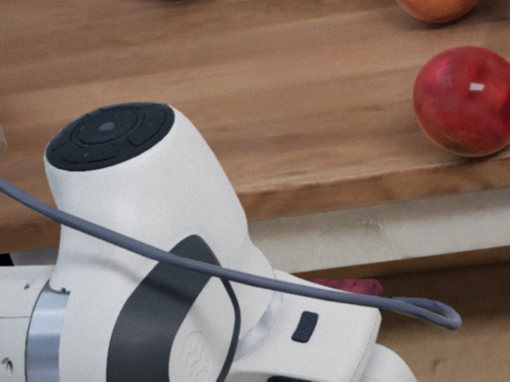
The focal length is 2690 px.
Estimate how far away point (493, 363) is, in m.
2.018
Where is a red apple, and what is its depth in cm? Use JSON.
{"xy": [450, 109], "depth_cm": 184.2}
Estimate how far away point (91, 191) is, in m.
1.344
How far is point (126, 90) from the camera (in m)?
2.143
